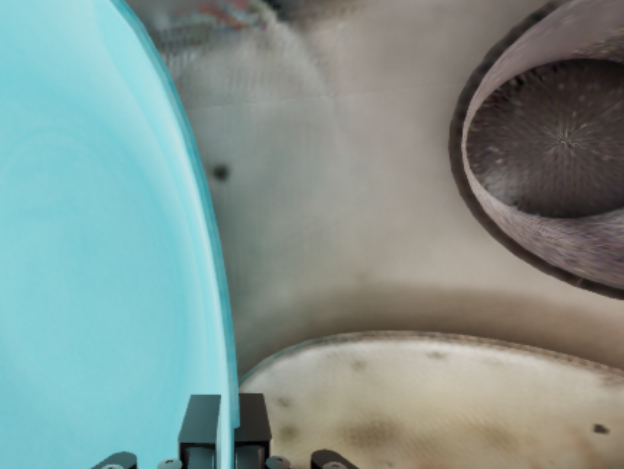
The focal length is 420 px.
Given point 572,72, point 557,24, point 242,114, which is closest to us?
point 557,24

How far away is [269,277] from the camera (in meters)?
0.16

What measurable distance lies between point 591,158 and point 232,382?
4.36 inches

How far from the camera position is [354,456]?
159 millimetres

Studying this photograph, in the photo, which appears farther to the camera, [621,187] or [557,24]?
[621,187]

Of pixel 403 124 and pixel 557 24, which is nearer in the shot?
pixel 557 24

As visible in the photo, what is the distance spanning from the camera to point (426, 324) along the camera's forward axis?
15.1 cm

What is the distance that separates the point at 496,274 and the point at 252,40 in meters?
0.11

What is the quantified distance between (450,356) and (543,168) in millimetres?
59

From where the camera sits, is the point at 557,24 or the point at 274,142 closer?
the point at 557,24

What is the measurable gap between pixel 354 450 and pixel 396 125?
0.371ft

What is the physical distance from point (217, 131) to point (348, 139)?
1.88 inches

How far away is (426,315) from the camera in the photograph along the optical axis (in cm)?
15.1

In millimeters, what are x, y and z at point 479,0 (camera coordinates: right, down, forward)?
(45, -66, 127)

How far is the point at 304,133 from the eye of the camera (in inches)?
5.72

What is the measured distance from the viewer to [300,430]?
0.16 meters

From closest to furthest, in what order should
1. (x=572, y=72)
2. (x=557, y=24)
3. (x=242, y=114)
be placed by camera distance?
(x=557, y=24) → (x=572, y=72) → (x=242, y=114)

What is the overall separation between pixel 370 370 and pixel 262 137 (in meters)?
0.09

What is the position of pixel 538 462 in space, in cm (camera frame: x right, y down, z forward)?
(6.6, 6.8, 14.6)

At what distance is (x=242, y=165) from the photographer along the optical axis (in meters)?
0.15

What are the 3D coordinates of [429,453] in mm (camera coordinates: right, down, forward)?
(37, 72, 153)

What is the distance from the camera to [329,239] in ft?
0.50

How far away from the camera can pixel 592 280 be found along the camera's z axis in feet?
0.26
